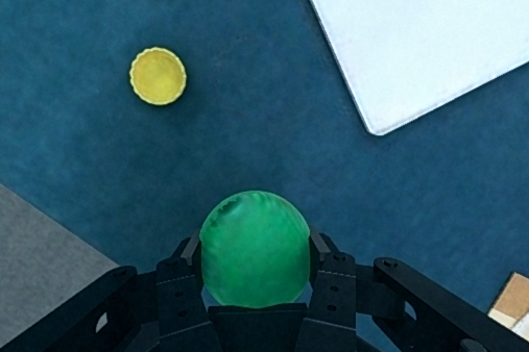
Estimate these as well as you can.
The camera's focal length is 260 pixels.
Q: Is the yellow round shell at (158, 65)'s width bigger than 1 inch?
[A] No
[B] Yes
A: B
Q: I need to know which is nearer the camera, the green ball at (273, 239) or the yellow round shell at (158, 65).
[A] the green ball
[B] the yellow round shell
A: A
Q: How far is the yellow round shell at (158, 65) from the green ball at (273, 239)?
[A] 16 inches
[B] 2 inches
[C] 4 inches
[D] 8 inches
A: D
